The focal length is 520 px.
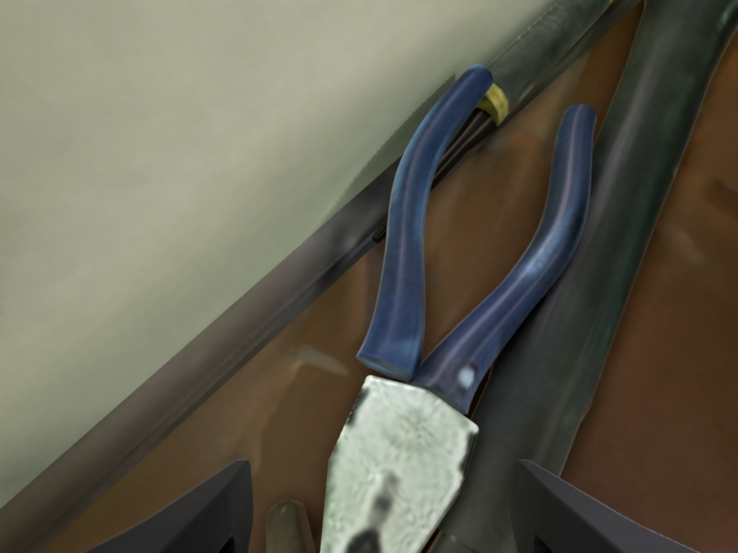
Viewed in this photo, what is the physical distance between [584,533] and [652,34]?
20.8cm

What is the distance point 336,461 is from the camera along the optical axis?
145 mm

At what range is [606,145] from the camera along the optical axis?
19.3cm

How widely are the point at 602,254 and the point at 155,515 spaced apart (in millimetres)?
151

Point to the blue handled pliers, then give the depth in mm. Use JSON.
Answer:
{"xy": [413, 457], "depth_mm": 143}

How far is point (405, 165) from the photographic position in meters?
0.184

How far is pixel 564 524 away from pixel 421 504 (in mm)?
63

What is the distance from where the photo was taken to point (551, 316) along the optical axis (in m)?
0.166

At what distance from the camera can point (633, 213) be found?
179mm

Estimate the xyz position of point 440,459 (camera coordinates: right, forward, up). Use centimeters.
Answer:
(1.9, 14.1, -4.9)

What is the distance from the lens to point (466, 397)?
0.151m

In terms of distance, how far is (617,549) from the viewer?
2.57 inches

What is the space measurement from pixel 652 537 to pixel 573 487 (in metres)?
0.020

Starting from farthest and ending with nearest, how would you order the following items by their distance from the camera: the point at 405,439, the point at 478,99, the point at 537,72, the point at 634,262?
the point at 537,72 → the point at 478,99 → the point at 634,262 → the point at 405,439

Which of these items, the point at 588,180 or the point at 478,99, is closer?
the point at 588,180

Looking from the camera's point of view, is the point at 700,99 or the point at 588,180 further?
the point at 700,99

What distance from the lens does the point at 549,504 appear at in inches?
3.38

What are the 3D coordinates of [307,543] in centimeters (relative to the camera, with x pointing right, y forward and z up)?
(-1.8, 15.1, -7.7)
